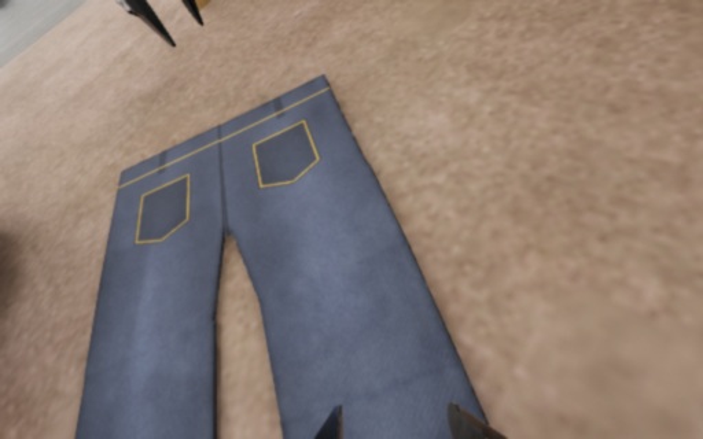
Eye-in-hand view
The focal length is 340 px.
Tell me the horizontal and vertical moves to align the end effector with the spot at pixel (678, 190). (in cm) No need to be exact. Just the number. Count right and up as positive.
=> 19, 8
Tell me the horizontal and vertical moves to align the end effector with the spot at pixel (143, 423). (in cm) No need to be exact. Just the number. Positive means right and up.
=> -16, -9
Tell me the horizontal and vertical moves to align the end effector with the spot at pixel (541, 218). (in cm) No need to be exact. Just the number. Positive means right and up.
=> 12, 6
